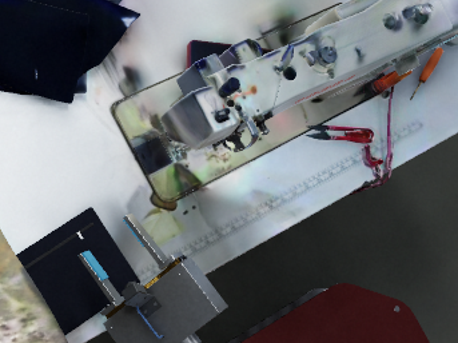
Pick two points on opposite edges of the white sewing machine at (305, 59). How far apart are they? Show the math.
Real size ≈ 16.5 cm
Edges: (288, 27), (334, 114)
Apparent size = √((334 - 288)² + (114 - 27)²) = 98 px
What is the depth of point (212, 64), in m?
1.428
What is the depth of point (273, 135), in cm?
167.3
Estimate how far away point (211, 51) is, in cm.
165.2
